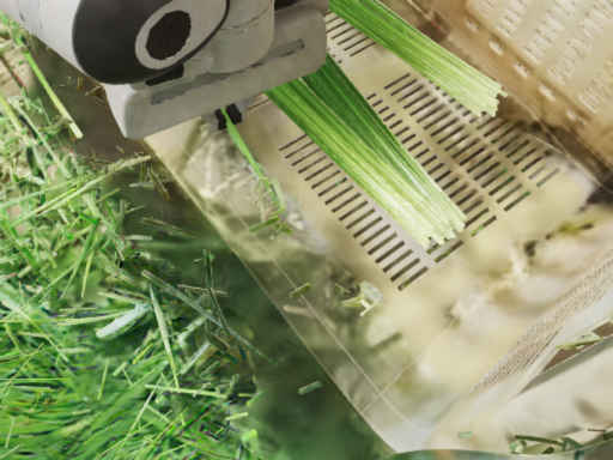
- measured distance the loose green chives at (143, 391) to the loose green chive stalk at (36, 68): 38.9cm
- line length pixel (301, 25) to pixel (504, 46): 25.7cm
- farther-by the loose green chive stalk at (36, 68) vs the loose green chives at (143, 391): 15.5cm
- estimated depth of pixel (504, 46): 60.4cm
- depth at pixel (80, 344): 50.1cm
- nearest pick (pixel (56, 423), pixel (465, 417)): Pixel (465, 417)
